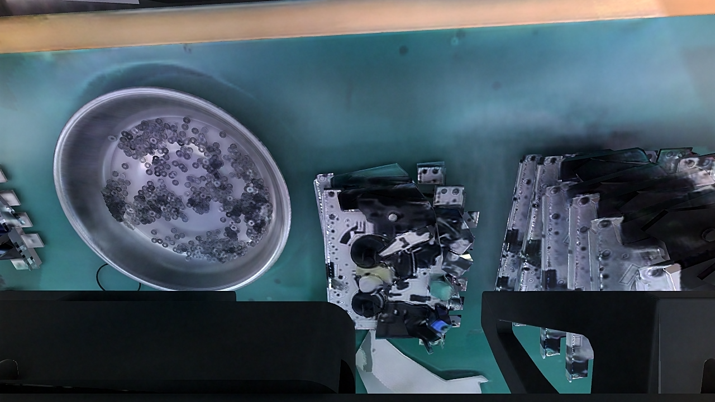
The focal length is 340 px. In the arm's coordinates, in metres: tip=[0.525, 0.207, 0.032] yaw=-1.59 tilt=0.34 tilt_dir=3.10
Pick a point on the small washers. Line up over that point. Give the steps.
Small washers: at (236, 208)
Going straight down, the gripper lands at: (359, 223)
Gap right in the image ≈ -0.079 m
Gap up in the image ≈ 0.000 m
Image right, in the arm's axes = (cos(yaw), sin(yaw)) = (cos(-1.59), sin(-1.59)) = (-0.019, -1.000)
Image up, in the arm's axes = (-sin(yaw), cos(yaw)) = (1.000, -0.019)
Move = gap right × image right + gap up × image up = -0.079 × (-0.019, -1.000) + 0.000 × (1.000, -0.019) = (0.002, 0.079) m
New position = tip + move = (0.525, 0.207) + (0.002, 0.079) = (0.527, 0.286) m
Length of the move = √(0.002² + 0.079²) = 0.079 m
Lined up before the move (within 0.02 m)? 0.079 ≥ 0.02, so no
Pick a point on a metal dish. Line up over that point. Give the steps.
Metal dish: at (85, 159)
Going straight down, the gripper lands at: (359, 223)
Gap right in the image ≈ -0.158 m
Gap up in the image ≈ 0.036 m
Image right, in the arm's axes = (cos(yaw), sin(yaw)) = (cos(-1.59), sin(-1.59)) = (-0.019, -1.000)
Image up, in the arm's axes = (-sin(yaw), cos(yaw)) = (1.000, -0.019)
Move = gap right × image right + gap up × image up = -0.158 × (-0.019, -1.000) + 0.036 × (1.000, -0.019) = (0.039, 0.157) m
New position = tip + move = (0.525, 0.207) + (0.039, 0.157) = (0.564, 0.364) m
Length of the move = √(0.039² + 0.157²) = 0.162 m
Lined up before the move (within 0.02 m)? 0.162 ≥ 0.02, so no
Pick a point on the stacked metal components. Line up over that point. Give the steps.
Stacked metal components: at (17, 247)
Going straight down, the gripper lands at: (359, 223)
Gap right in the image ≈ -0.227 m
Gap up in the image ≈ -0.026 m
Image right, in the arm's axes = (cos(yaw), sin(yaw)) = (cos(-1.59), sin(-1.59)) = (-0.019, -1.000)
Image up, in the arm's axes = (-sin(yaw), cos(yaw)) = (1.000, -0.019)
Move = gap right × image right + gap up × image up = -0.227 × (-0.019, -1.000) + (-0.026) × (1.000, -0.019) = (-0.022, 0.227) m
New position = tip + move = (0.525, 0.207) + (-0.022, 0.227) = (0.503, 0.434) m
Length of the move = √((-0.022)² + 0.227²) = 0.228 m
Lined up before the move (within 0.02 m)? 0.228 ≥ 0.02, so no
